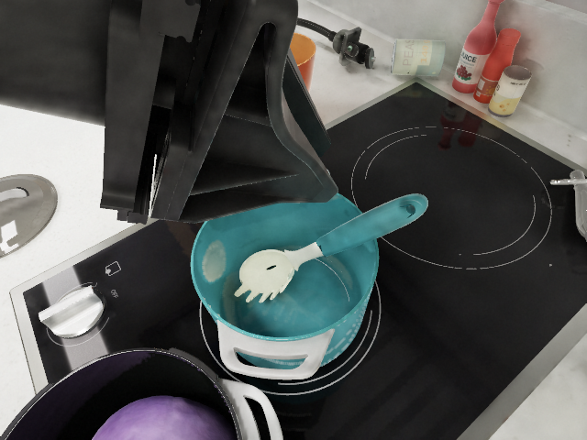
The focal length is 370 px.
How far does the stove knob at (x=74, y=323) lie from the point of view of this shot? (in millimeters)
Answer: Around 279 mm.
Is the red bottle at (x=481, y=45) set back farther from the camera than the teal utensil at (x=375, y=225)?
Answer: yes
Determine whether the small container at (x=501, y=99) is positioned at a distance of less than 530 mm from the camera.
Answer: yes
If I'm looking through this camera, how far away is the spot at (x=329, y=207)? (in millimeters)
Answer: It's roughly 261 mm from the lens.
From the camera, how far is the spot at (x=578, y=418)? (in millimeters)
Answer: That's 233 mm.
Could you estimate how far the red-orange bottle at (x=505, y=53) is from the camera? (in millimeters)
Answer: 388 mm from the camera.
